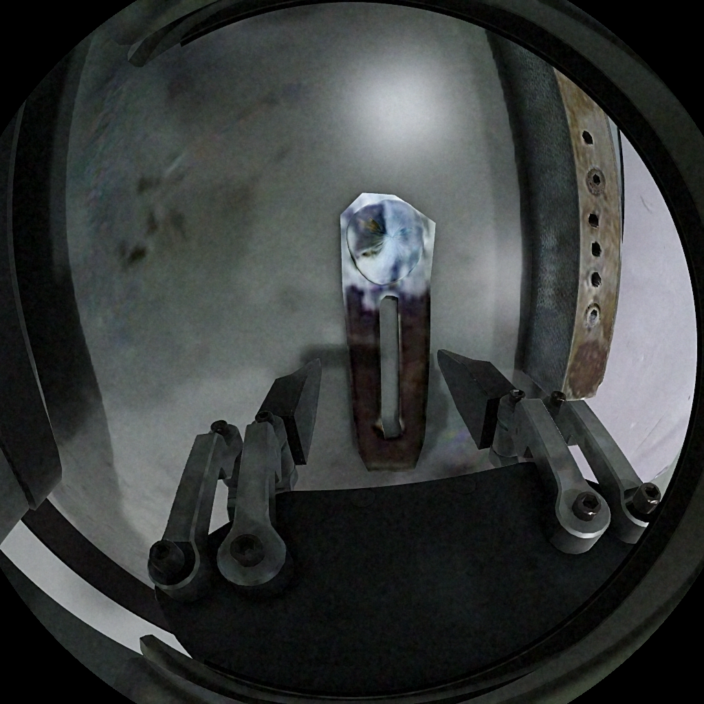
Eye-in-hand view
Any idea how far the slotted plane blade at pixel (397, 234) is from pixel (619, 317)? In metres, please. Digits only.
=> 0.164
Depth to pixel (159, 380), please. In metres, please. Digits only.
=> 0.161
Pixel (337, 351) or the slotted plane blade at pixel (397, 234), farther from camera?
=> pixel (337, 351)
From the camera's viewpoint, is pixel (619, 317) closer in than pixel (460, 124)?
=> No.
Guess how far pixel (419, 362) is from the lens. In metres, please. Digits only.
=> 0.145
